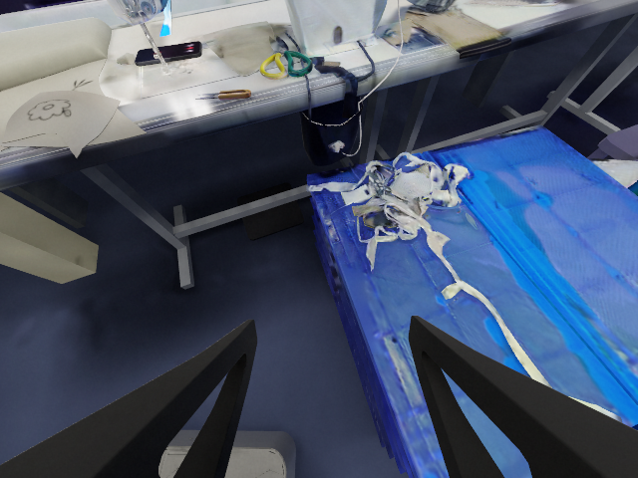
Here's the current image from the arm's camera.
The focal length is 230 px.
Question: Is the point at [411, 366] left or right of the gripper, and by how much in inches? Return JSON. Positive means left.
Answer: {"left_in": -6.3}

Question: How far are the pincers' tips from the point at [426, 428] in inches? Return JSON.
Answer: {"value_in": 16.9}

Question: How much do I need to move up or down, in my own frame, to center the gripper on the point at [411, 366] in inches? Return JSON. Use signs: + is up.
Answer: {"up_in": -12.0}

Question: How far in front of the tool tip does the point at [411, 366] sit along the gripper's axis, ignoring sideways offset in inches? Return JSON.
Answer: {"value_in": 9.2}

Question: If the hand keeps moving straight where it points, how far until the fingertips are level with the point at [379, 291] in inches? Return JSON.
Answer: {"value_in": 13.6}

